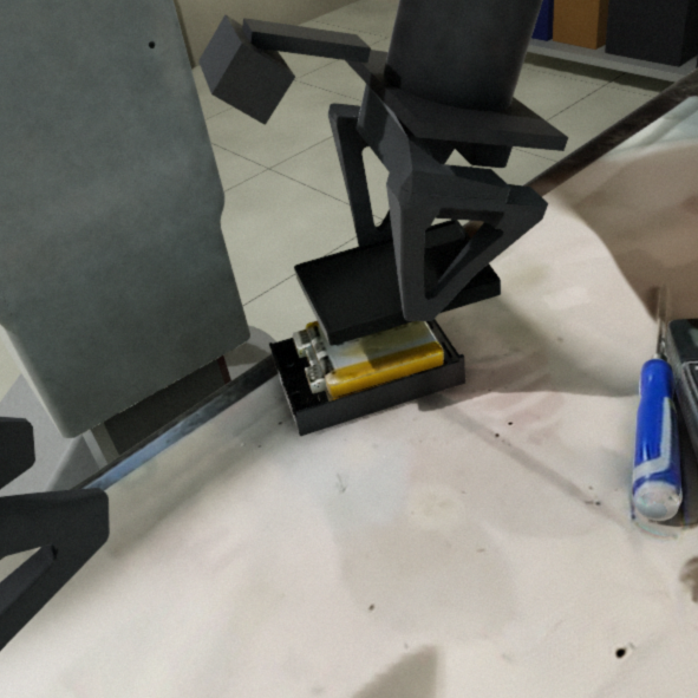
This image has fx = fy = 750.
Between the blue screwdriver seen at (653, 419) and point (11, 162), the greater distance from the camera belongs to point (11, 162).
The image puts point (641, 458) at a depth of 326 millimeters.
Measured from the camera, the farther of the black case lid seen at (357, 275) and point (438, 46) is the black case lid seen at (357, 275).
